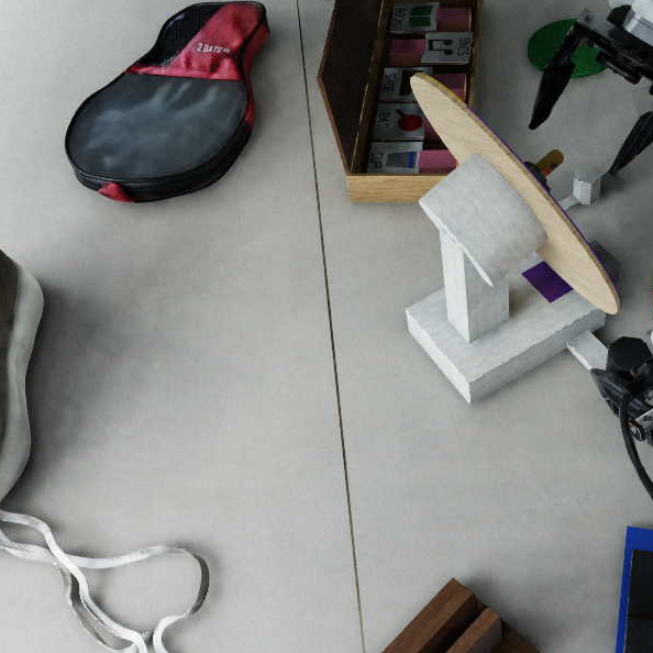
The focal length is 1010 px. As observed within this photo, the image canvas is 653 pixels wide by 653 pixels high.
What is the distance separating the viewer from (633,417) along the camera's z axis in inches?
25.94

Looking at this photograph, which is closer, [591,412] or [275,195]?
[591,412]

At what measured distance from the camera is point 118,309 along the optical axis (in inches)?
33.41

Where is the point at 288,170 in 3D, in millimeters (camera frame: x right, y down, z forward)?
(-35, -142, 920)

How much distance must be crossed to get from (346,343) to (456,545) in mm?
190

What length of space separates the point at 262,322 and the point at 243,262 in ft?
0.229

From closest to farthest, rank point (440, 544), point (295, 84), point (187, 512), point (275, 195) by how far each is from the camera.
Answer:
point (440, 544) → point (187, 512) → point (275, 195) → point (295, 84)

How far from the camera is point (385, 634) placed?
646mm

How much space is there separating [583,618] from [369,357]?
0.250 m

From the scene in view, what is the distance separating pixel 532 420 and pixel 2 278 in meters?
0.421

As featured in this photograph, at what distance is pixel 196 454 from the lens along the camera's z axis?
75.0 centimetres

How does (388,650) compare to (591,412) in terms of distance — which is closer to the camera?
(388,650)

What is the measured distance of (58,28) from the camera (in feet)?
3.658

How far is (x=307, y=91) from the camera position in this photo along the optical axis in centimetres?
98.5

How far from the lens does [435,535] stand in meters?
0.682

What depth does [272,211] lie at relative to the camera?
89.2 cm

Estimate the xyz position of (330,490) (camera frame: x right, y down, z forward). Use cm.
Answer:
(0.3, 11.5, 71.5)
